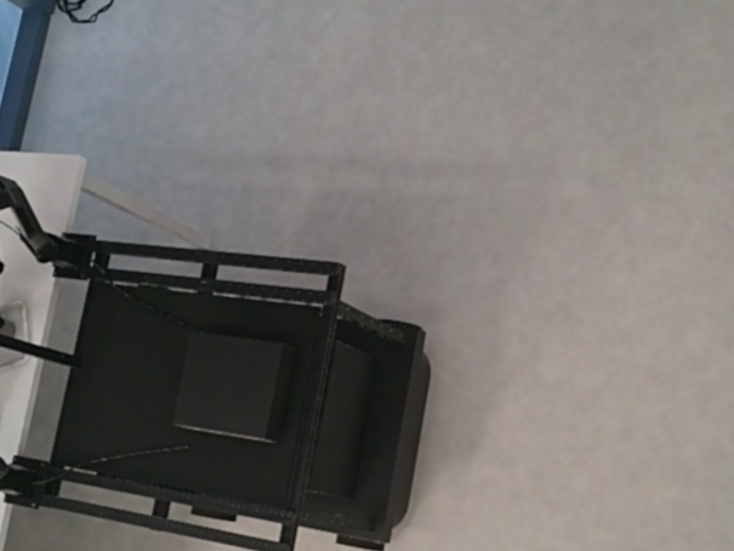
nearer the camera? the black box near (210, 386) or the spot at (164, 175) The black box near (210, 386).
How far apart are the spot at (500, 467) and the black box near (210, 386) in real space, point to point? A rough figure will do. ~0.9 m.
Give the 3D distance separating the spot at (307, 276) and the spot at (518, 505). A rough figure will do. ~1.0 m.
